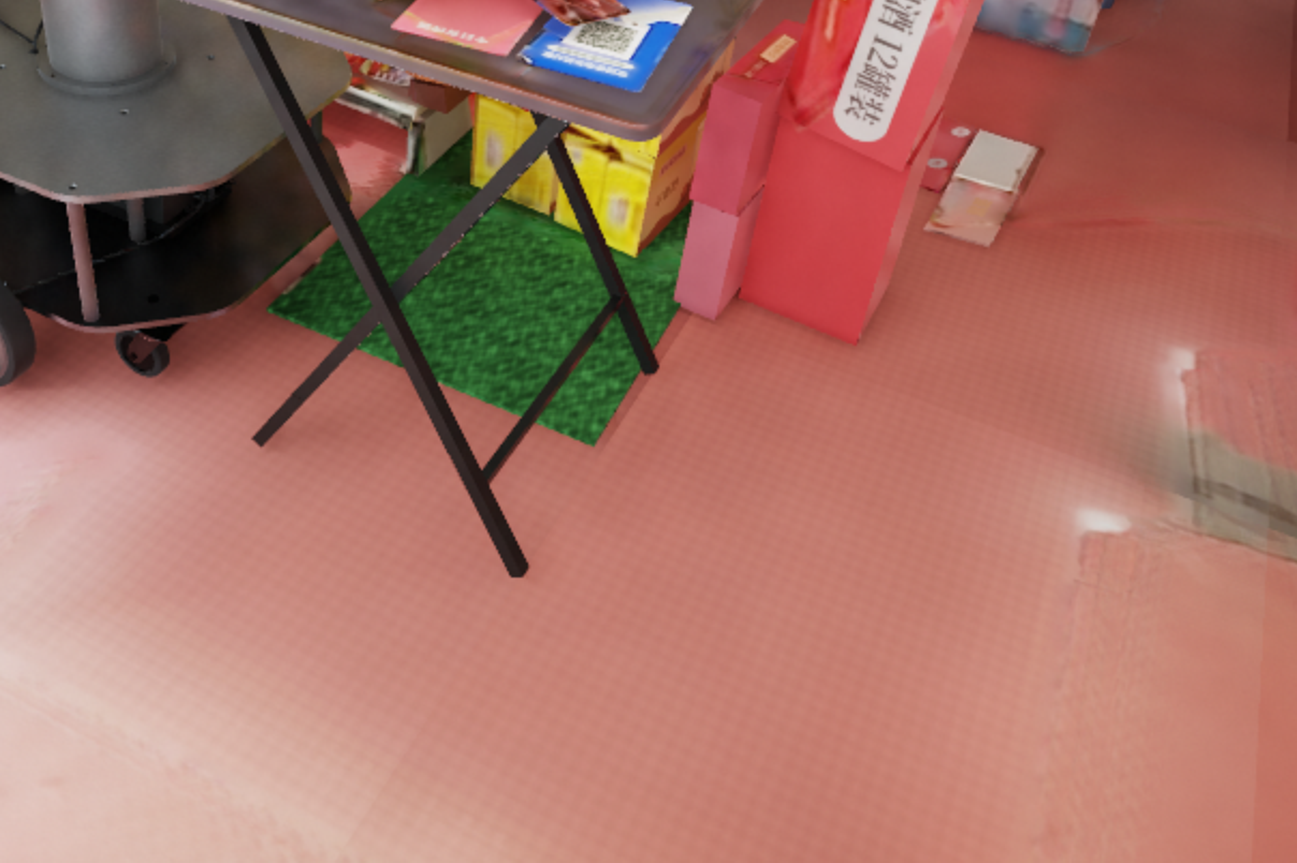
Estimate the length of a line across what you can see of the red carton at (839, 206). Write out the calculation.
Physical size ~ 23.6 cm
Edge pixels: (764, 183), (906, 228)
Size in pixels = sqrt((906 - 764)**2 + (228 - 183)**2) = 149 px
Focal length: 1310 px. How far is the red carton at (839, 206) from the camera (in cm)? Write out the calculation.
Distance from the camera = focal length * physical size / size in pixels = 1310 * 23.6 / 149 = 207.5 cm
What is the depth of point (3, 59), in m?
1.863
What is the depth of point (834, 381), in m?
1.991
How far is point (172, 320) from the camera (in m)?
1.757
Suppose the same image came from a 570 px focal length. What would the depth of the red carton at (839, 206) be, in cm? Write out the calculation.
Distance from the camera = focal length * physical size / size in pixels = 570 * 23.6 / 149 = 90.3 cm
